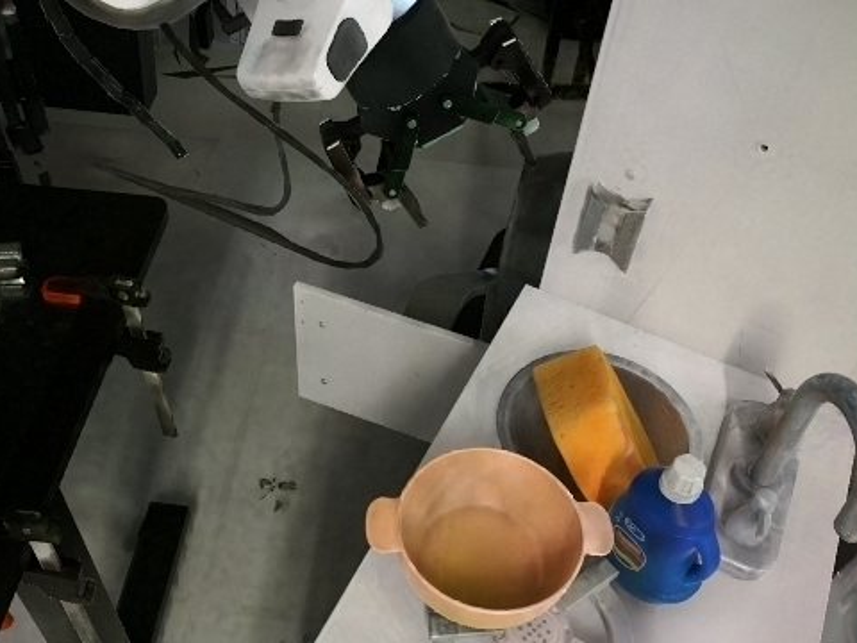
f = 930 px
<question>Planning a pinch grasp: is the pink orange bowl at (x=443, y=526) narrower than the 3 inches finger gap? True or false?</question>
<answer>False</answer>
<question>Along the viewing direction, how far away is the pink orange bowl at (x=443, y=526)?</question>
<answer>About 24.8 inches</answer>
